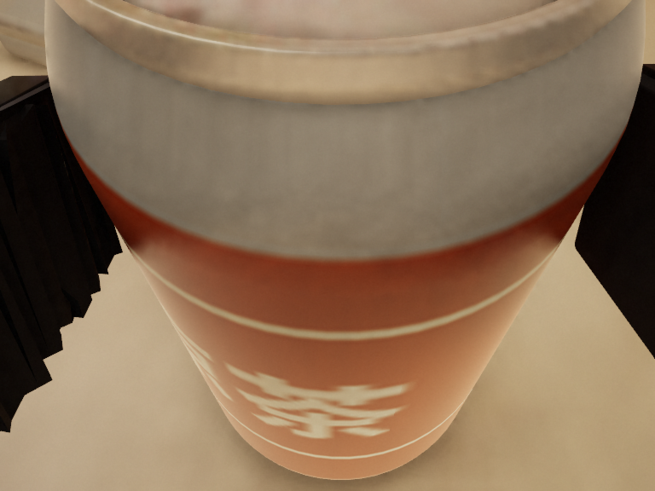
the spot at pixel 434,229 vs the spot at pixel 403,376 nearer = the spot at pixel 434,229
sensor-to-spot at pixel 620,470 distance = 13.1 cm
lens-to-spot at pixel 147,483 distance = 13.1 cm
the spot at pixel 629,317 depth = 6.9 cm
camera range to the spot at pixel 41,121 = 6.4 cm
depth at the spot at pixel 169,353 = 15.0 cm
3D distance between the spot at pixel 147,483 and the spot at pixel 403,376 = 9.2 cm
